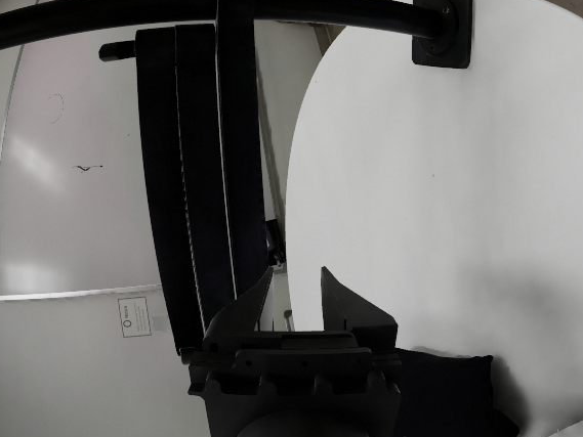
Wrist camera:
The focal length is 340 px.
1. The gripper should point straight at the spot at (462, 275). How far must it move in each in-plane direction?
Right: 0.148 m, down: 0.028 m
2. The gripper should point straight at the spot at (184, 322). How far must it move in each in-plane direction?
Left: 0.084 m, down: 0.051 m
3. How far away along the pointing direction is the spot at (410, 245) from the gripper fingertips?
0.136 m
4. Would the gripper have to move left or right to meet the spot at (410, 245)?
Right
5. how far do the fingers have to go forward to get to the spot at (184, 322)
0.027 m
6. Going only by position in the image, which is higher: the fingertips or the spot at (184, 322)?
The fingertips
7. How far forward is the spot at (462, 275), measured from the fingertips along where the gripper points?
0.057 m
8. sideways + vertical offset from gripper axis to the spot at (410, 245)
Right: 0.125 m, down: 0.020 m
